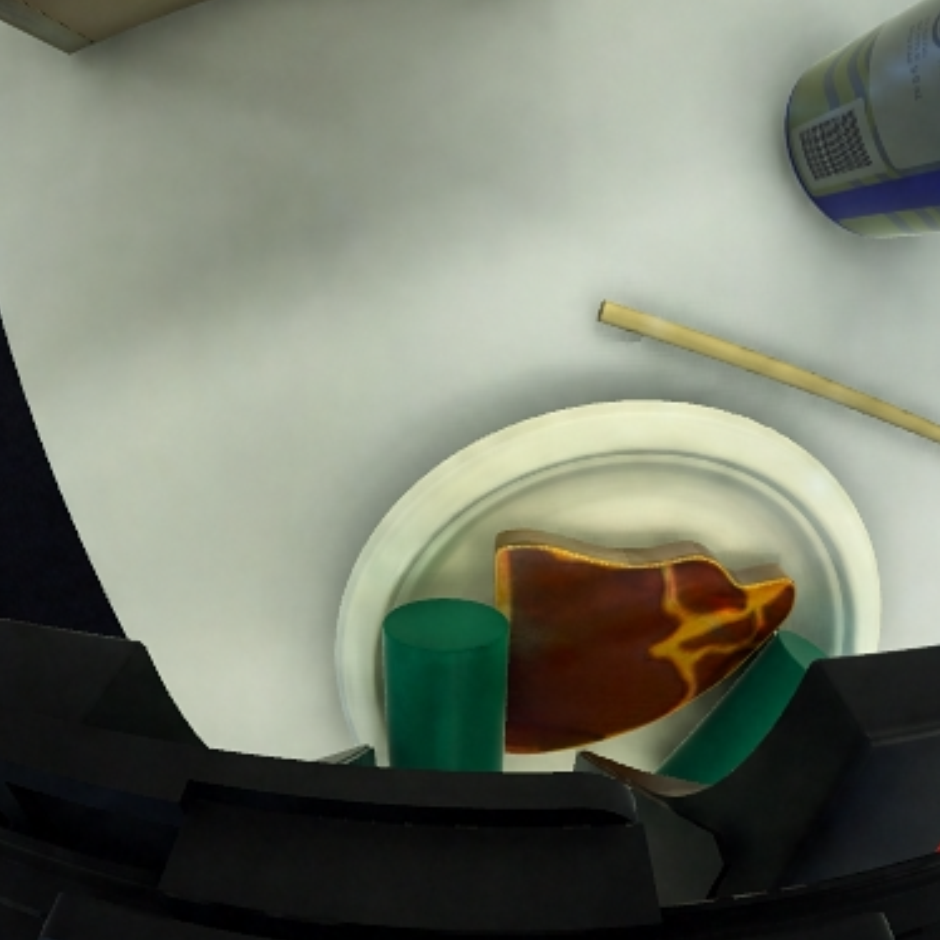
The distance separating the toy steak @ (x=601, y=679) from the fingertips is 0.040 metres.
Given the chopstick @ (x=873, y=408) and pixel (x=664, y=727), the closer one to the gripper is pixel (x=664, y=727).
Looking down the gripper's axis, the fingertips are behind pixel (x=619, y=710) by 0.019 metres.
The horizontal offset in the image from the tool tip to pixel (x=619, y=710) is 0.039 metres right.
